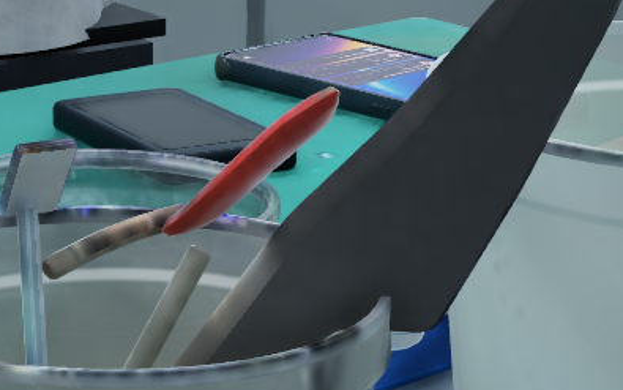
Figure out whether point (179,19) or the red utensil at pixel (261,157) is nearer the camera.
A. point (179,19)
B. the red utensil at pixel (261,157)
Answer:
B.
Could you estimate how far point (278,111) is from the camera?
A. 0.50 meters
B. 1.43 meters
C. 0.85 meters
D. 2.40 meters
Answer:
B.
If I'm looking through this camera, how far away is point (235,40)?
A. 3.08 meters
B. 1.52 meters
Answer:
A.
